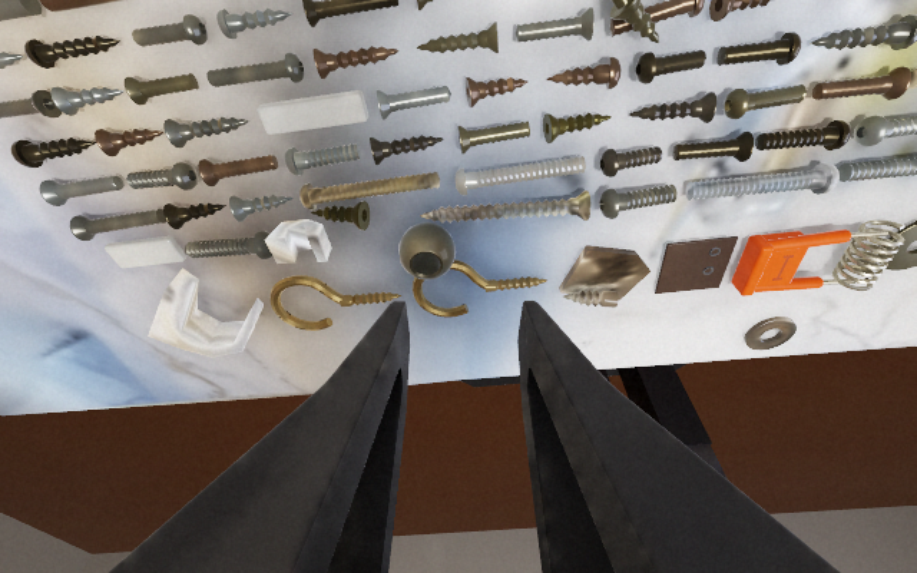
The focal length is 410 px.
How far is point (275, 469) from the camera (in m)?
0.045
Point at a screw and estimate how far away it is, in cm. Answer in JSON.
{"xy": [731, 103], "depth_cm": 10.3}
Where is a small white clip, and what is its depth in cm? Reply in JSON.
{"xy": [294, 235], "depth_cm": 12.6}
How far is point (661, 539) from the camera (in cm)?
3.8
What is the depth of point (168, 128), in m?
0.102
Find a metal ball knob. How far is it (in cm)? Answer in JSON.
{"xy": [433, 257], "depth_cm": 13.1}
